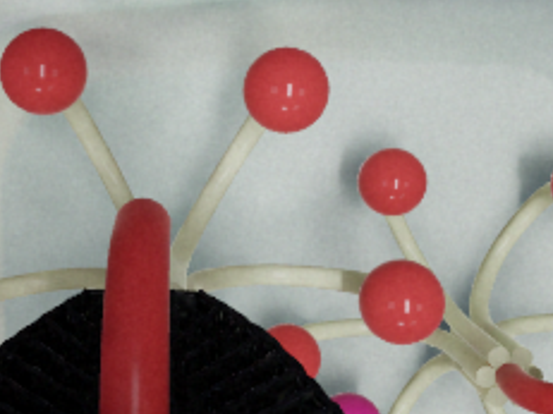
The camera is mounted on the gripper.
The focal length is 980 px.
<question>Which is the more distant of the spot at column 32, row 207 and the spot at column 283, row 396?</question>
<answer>the spot at column 32, row 207</answer>
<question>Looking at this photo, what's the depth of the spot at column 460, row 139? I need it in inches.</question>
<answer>About 12.4 inches.</answer>
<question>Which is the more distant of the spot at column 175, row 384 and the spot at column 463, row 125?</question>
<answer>The spot at column 463, row 125 is more distant.</answer>
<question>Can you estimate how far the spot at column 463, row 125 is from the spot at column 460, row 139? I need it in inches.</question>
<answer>It comes to 0.2 inches.</answer>
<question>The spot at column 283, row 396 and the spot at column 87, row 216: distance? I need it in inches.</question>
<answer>My estimate is 7.2 inches.</answer>
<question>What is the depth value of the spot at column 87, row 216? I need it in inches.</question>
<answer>12.1 inches, roughly.</answer>
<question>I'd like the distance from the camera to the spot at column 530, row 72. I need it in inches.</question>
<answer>Somewhere near 12.4 inches.</answer>
